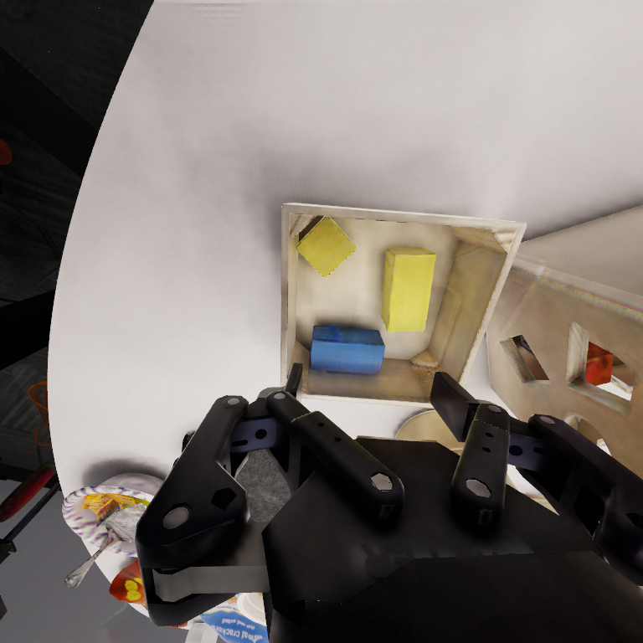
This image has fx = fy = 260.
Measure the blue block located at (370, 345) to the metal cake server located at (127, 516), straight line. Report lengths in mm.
362 millimeters

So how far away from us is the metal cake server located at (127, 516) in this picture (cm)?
30.7 centimeters

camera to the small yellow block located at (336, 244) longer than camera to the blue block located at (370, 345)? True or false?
false

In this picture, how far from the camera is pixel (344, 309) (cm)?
22.1 centimeters

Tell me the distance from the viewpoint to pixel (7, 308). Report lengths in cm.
35.5 centimeters

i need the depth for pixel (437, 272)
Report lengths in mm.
205 millimeters

